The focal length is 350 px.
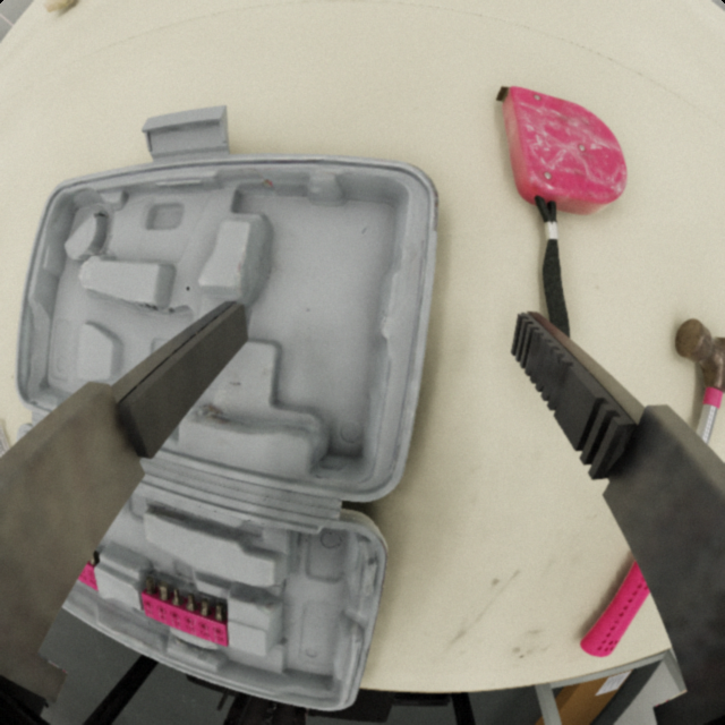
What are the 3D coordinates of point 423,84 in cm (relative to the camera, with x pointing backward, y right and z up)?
(-13.2, 2.9, 13.5)

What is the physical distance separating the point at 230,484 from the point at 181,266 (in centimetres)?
8.8

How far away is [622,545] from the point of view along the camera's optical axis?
5.03 inches

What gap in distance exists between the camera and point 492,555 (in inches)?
5.17

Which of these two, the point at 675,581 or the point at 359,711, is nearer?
the point at 675,581

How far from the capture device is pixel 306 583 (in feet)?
0.428

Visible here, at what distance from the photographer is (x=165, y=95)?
13.9 cm

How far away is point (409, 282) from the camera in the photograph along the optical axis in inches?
4.48

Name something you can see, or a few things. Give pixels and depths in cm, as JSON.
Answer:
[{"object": "pink tape measure", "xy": [593, 163], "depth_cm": 11.1}, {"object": "hammer", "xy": [713, 360], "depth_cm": 11.1}]

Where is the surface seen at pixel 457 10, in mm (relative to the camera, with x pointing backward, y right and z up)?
(-130, 57, 212)

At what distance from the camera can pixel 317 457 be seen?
123 mm

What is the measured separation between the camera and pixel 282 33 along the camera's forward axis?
0.135 meters

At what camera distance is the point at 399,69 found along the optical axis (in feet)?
0.434

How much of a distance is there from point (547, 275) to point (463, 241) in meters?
0.037

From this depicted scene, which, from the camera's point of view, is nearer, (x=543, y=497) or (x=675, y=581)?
(x=675, y=581)

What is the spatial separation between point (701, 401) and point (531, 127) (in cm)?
16.3

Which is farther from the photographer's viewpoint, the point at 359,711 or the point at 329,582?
the point at 359,711

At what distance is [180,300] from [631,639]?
318 mm
